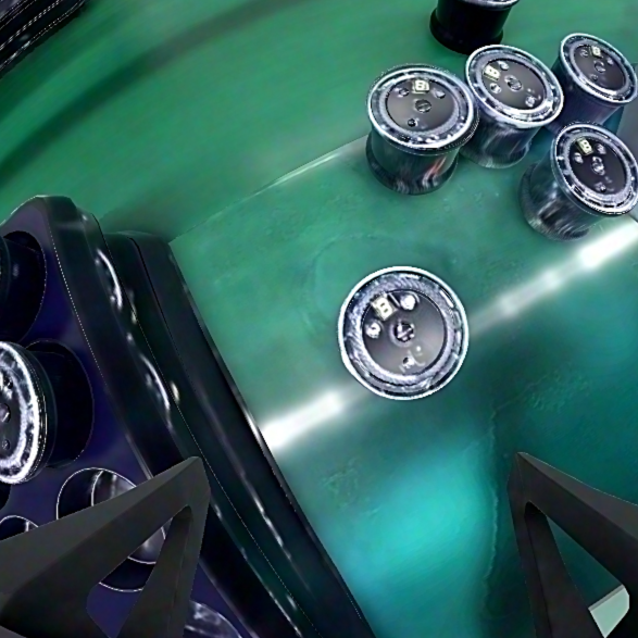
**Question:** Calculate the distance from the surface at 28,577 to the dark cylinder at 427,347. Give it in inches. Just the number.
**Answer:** 8.0

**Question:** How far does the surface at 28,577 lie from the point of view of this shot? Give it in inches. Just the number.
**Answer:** 1.7

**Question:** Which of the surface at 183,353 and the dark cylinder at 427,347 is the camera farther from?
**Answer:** surface at 183,353

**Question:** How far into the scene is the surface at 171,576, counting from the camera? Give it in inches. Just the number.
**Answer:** 3.4

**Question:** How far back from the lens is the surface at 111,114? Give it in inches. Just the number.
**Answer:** 13.3

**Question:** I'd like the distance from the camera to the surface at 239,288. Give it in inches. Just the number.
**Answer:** 11.9

